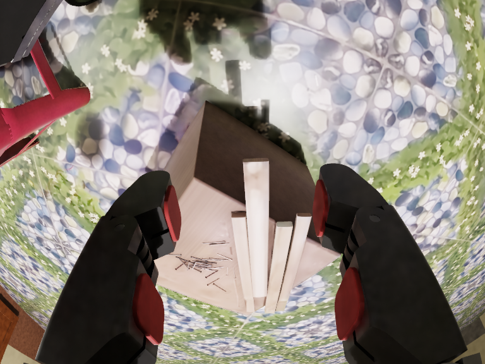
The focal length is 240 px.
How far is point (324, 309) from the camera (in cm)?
92.4
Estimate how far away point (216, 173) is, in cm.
26.8
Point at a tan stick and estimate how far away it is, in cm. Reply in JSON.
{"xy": [276, 276], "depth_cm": 31.7}
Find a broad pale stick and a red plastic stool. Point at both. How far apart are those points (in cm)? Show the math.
Broad pale stick: pixel (252, 172), depth ≈ 22.3 cm
Red plastic stool: pixel (74, 100), depth ≈ 37.0 cm
Gap in the image plane ≈ 37.5 cm
Depth gap = 37.0 − 22.3 = 14.7 cm
Straight-line distance = √(gap in the image plane² + depth gap²) = √(37.5² + 14.7²) = 40.3 cm
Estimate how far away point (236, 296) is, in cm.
36.8
